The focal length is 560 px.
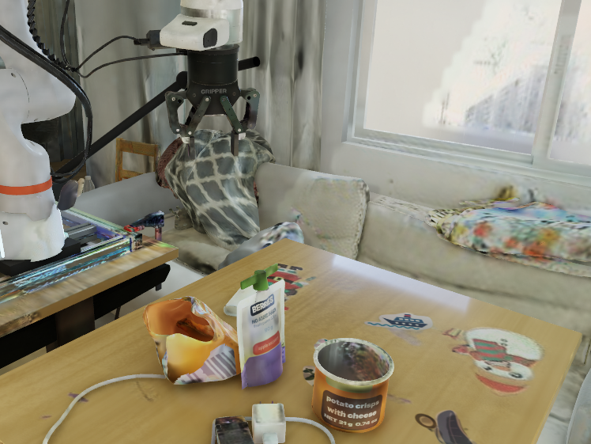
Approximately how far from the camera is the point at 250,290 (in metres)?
0.81

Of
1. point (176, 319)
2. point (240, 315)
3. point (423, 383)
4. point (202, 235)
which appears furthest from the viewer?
point (202, 235)

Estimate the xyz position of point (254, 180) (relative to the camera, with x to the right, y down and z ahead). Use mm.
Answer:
(-177, -181, 2419)

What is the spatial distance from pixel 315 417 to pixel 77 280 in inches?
31.38

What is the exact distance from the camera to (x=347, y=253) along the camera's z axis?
2.27 m

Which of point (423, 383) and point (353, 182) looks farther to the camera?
point (353, 182)

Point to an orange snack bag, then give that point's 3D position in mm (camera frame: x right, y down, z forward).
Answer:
(193, 358), at (-111, 147, 602)

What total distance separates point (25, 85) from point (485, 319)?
0.92 m

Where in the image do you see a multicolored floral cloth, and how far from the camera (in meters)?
[538, 245], 1.854 meters

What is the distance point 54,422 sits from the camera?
1.818 ft

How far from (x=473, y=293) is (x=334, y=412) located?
4.853 feet

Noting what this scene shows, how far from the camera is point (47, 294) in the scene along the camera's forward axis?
3.758 feet

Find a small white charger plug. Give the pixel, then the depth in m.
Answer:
(271,414), 0.553 m

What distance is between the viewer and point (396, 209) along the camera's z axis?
221.6cm

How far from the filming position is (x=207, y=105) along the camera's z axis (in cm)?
82.6

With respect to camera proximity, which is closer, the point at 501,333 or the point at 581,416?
the point at 501,333

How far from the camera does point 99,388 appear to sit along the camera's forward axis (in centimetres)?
60.8

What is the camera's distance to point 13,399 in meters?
0.58

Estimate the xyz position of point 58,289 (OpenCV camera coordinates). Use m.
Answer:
(-0.503, 0.143, 1.167)

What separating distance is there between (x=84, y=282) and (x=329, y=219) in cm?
121.1
